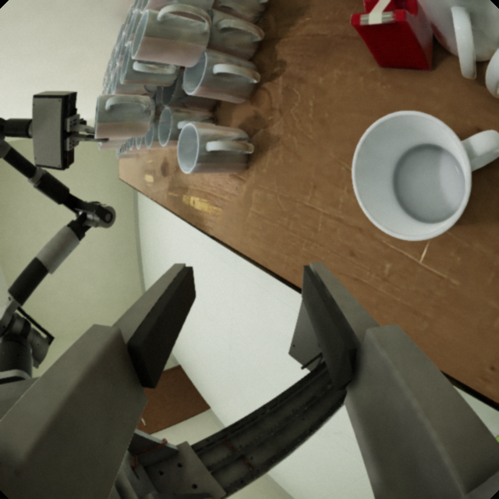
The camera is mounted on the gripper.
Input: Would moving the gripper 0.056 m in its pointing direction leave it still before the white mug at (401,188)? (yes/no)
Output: Yes.
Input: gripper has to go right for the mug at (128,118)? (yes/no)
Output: No.
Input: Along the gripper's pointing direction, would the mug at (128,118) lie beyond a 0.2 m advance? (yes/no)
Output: Yes.
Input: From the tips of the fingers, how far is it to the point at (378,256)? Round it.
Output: 0.21 m.
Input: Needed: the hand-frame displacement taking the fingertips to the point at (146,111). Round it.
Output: 0.18 m to the left, then 0.17 m up, then 0.31 m forward.
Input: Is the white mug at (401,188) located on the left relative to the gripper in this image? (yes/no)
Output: No.
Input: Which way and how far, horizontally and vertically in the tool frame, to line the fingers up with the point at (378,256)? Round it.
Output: 0.14 m to the right, then 0.04 m down.
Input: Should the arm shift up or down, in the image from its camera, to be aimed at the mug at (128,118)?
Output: Up.
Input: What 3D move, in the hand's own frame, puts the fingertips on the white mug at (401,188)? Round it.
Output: 0.15 m to the right, then 0.04 m up, then 0.13 m forward.
